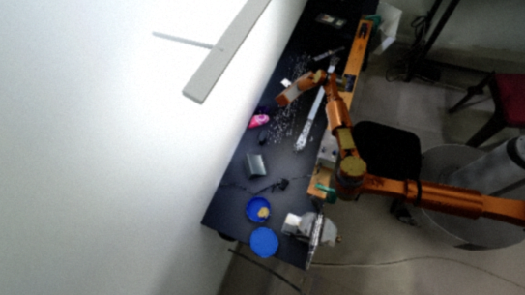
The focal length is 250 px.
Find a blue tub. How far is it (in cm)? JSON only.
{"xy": [256, 206], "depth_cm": 92.0}
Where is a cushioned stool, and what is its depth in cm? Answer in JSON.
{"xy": [517, 93], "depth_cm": 137.3}
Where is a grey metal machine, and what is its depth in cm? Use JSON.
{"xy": [313, 226], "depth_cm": 78.5}
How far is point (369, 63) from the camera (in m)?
2.240
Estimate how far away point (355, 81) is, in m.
1.093
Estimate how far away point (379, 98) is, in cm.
203.4
